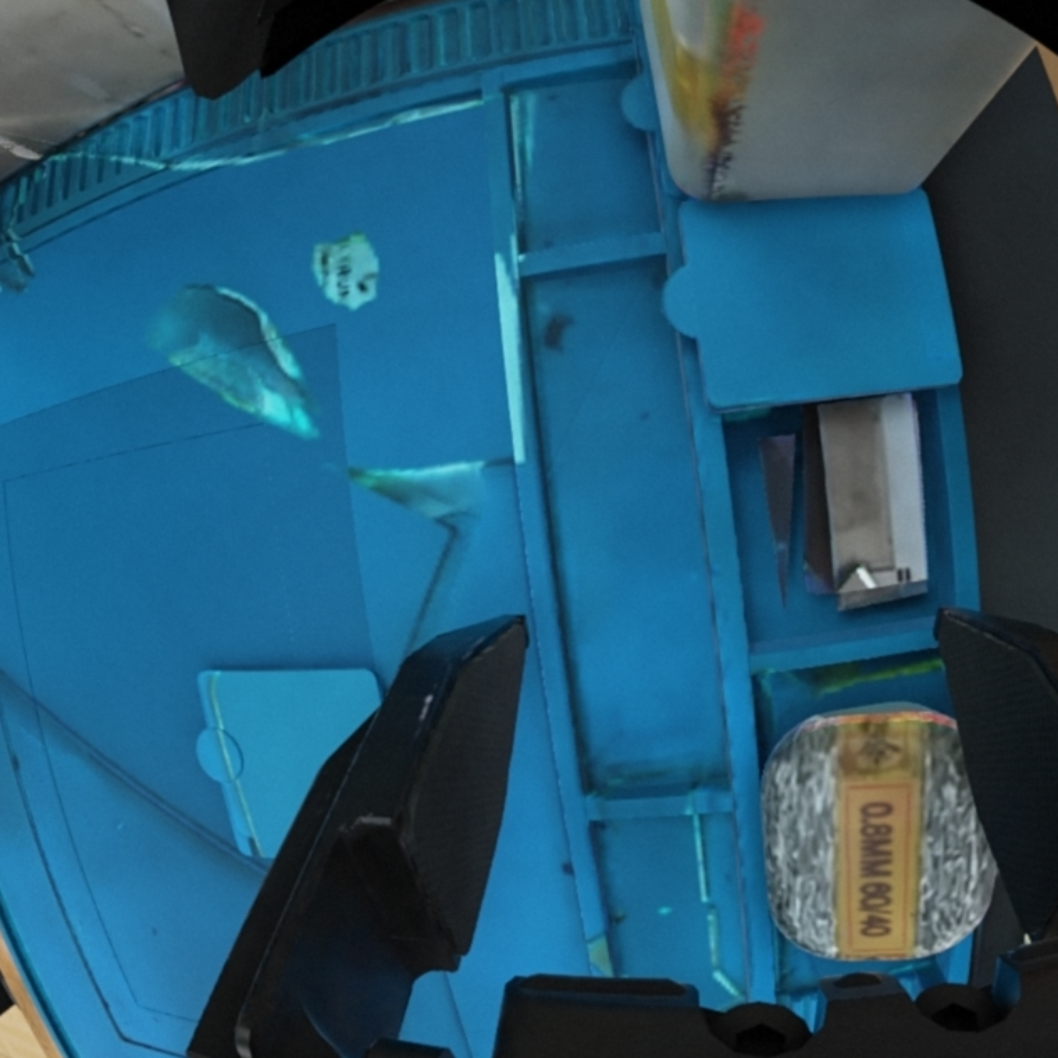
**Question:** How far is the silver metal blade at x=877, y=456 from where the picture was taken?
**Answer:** About 12.9 centimeters.

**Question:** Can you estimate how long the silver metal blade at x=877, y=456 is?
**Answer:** Around 3.5 centimeters long.

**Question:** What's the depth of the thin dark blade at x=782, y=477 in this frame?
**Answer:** 13.2 centimeters, roughly.

